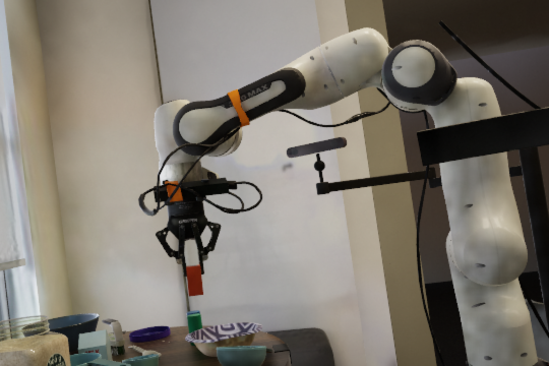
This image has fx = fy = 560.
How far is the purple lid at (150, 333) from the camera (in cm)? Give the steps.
Actual size ≈ 9.3 cm
Edges: (129, 338), (169, 330)
Size in the image = √((169 - 129)² + (338 - 330)²) = 41 px
Distance = focal length · actual size / size in the image = 560 · 9.3 / 41 = 127.0 cm
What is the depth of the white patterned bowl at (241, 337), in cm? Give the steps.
Actual size ≈ 12.5 cm
Edges: (196, 345), (261, 329)
Size in the image = √((261 - 196)² + (345 - 329)²) = 67 px
Distance = focal length · actual size / size in the image = 560 · 12.5 / 67 = 104.5 cm
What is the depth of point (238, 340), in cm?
103.5
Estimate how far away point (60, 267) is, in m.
2.73
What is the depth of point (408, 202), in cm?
261.0
